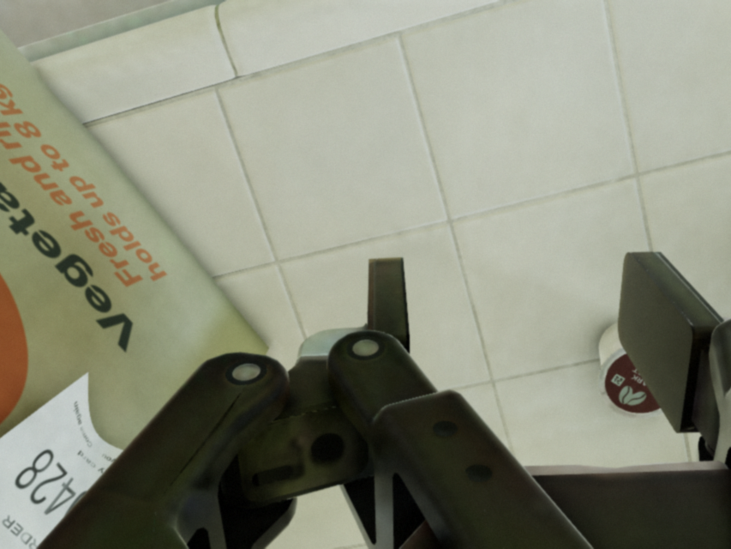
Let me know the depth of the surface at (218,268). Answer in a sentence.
Looking through the camera, the surface at (218,268) is about 48.7 cm away.
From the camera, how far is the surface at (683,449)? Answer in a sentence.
Relative to the camera, the surface at (683,449) sits at a depth of 49.4 cm.
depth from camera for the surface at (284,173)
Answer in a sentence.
Relative to the camera, the surface at (284,173) sits at a depth of 45.8 cm.
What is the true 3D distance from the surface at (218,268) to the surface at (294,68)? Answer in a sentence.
Taking depth into account, the surface at (218,268) and the surface at (294,68) are 13.6 cm apart.
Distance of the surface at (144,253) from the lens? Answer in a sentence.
The range from the camera to the surface at (144,253) is 44.6 cm.
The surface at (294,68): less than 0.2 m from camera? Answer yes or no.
no
